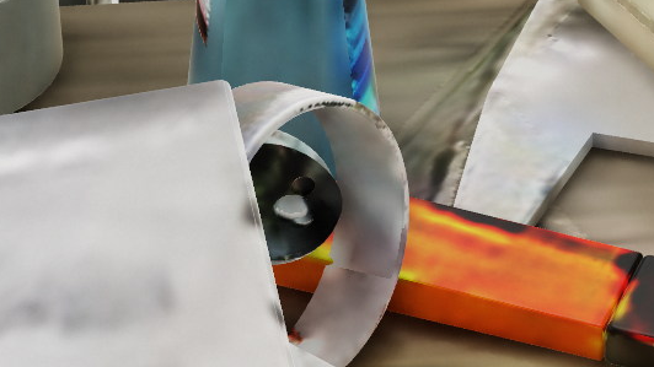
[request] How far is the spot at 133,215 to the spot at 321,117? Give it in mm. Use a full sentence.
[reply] The spot at 321,117 lies at a distance from the spot at 133,215 of about 123 millimetres.
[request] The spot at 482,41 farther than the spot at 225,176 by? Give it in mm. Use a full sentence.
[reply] Subtracting the depth of the spot at 225,176 from that of the spot at 482,41 gives 269 millimetres.
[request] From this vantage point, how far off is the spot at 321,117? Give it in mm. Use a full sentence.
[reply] The spot at 321,117 sits 776 millimetres from the camera.
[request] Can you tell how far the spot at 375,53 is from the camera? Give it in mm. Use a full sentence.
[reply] From the lens, the spot at 375,53 is about 940 millimetres away.
